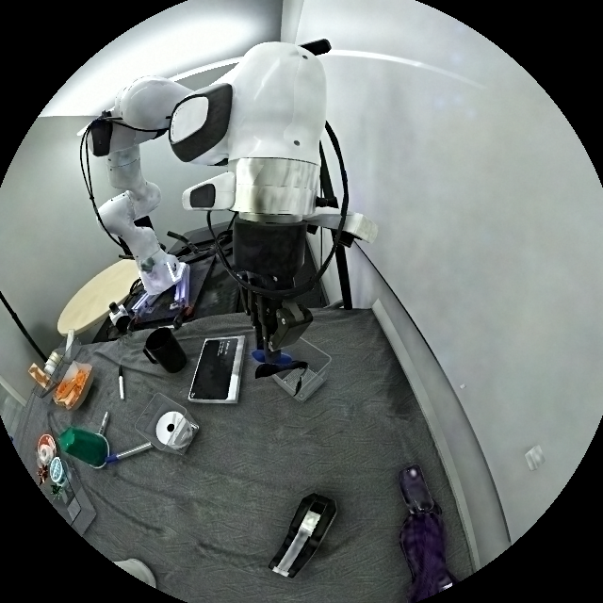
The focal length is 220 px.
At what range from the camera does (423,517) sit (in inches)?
7.17

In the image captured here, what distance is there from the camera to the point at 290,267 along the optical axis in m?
0.203

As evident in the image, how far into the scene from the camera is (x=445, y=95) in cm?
15.0

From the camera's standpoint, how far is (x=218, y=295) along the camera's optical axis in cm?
79.0

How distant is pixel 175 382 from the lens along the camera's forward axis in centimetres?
49.0

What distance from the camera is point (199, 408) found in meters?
0.433

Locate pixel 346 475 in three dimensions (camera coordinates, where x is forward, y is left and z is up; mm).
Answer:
(301, -79, -305)

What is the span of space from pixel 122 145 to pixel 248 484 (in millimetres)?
752

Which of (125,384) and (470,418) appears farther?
(125,384)

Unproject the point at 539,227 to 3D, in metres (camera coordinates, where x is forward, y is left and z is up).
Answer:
(0.107, -0.213, 0.066)

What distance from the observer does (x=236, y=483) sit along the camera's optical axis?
0.298m

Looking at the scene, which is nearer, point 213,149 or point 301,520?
point 213,149

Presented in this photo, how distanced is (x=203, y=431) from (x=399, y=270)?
55.0 cm

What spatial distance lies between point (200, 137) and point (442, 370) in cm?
45.5

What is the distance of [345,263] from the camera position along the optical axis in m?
0.545

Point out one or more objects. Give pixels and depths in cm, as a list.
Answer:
- purple folded umbrella [418,521]: 18.0 cm
- stop button box [116,317]: 66.3 cm
- black tape dispenser [308,521]: 20.3 cm
- green cup [95,444]: 28.1 cm
- flat box [220,369]: 49.6 cm

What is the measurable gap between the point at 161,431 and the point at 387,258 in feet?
2.108

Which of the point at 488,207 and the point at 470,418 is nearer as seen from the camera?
the point at 488,207
